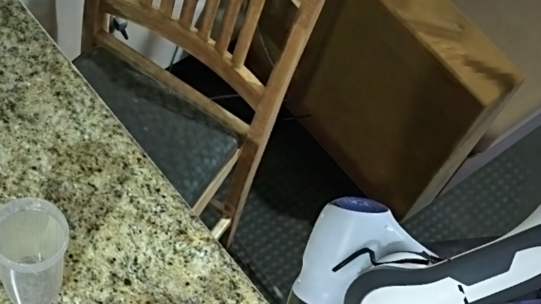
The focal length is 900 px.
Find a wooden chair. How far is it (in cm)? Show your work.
Position in the image: (188, 135)
Endpoints: (80, 49), (273, 124)
Apparent size = √((273 - 80)² + (124 - 49)²) = 207 px
Real size ≈ 45.4 cm
Depth = focal length · real size / apparent size = 900 · 45.4 / 207 = 197.4 cm
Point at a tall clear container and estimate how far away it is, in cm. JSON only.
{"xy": [33, 226], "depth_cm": 121.1}
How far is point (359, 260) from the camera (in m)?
1.046
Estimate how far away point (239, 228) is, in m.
2.505
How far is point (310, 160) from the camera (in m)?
2.646
